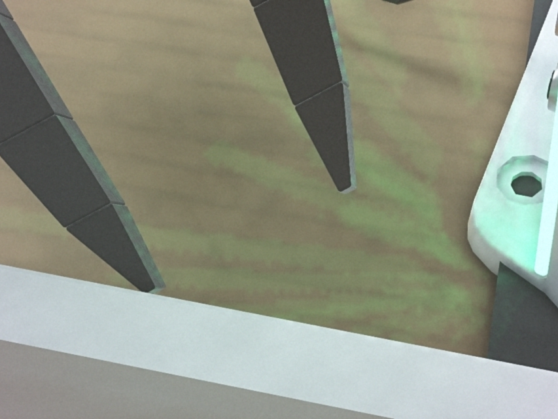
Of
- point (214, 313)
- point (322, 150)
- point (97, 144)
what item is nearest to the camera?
point (214, 313)

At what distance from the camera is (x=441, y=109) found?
544 millimetres

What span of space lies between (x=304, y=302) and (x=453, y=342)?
1.61 inches

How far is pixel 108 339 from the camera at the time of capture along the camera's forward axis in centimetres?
36.5

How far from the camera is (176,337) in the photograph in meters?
0.365

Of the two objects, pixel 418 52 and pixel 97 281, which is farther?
pixel 418 52

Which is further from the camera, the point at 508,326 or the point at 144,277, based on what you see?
the point at 508,326

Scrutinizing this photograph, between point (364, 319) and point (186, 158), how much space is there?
0.073 metres

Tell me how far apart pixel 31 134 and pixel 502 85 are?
0.581 feet

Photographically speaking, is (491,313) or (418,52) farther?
(418,52)

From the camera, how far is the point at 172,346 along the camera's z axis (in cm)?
36.3

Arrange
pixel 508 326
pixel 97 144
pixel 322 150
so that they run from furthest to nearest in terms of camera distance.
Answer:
pixel 97 144, pixel 508 326, pixel 322 150

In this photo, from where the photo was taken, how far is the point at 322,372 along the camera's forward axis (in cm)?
35.9

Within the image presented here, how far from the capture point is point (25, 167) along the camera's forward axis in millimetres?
419

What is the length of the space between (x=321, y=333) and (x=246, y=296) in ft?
0.476

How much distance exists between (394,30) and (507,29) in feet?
0.109

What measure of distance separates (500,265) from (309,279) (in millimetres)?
51

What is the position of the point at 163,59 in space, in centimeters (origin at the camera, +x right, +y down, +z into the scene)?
(-3.4, -4.4, 55.9)

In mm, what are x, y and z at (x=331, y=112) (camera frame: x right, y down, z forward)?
(11, -21, 411)

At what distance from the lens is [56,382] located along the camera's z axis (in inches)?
14.70

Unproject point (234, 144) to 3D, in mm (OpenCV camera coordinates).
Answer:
(-13, -18, 539)

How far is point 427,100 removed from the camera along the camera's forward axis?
1.793 feet

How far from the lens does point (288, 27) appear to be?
412 mm
